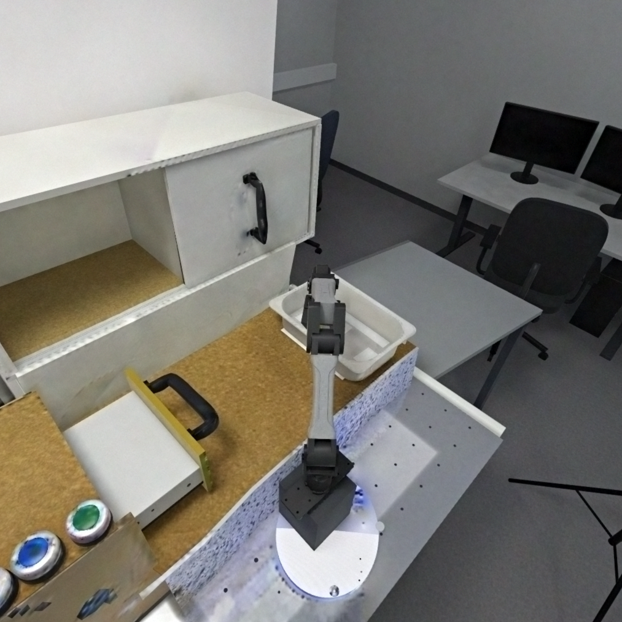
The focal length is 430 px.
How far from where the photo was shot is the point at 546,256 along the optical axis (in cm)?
227.2

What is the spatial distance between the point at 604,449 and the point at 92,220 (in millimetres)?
2698

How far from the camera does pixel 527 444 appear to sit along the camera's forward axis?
2.335 metres

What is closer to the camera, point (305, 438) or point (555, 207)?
point (305, 438)

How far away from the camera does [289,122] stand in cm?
123.1

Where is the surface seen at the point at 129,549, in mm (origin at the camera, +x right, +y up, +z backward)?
(-348, -456, -821)

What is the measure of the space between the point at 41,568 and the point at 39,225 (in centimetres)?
88.6

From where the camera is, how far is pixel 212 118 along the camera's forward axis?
1.224 m

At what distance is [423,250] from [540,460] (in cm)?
127.6

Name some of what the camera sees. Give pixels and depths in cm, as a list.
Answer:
- blue button lens (39, 548): 69.6 cm
- blue-topped button (58, 557): 70.4 cm
- green-topped button (90, 534): 72.1 cm
- green button lens (86, 515): 73.9 cm
- box drawer (137, 454): 98.9 cm
- sliding cabinet door (241, 191): 120.3 cm

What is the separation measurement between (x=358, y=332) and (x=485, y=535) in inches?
49.30

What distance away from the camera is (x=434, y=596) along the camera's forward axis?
1778 mm

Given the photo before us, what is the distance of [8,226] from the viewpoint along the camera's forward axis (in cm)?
113.6

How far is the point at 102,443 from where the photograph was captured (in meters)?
1.008

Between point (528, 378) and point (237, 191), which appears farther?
point (528, 378)

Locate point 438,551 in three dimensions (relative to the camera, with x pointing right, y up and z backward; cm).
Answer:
(56.8, -107.4, -190.7)

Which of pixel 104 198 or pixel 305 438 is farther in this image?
pixel 104 198

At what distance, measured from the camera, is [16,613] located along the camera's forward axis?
2.223ft
